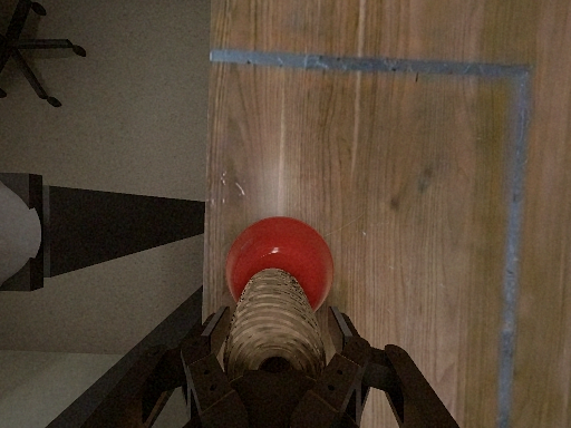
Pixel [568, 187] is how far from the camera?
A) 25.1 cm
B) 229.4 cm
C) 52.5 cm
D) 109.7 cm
A) 25.1 cm
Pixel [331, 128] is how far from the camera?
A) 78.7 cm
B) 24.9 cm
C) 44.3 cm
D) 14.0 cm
B) 24.9 cm
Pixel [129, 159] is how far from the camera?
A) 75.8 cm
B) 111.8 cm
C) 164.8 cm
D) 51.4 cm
B) 111.8 cm
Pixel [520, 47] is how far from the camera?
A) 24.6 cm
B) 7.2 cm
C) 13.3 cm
A) 24.6 cm
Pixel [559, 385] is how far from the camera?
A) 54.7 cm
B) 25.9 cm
B) 25.9 cm
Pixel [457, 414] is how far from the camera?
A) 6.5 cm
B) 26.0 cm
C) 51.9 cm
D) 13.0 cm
B) 26.0 cm
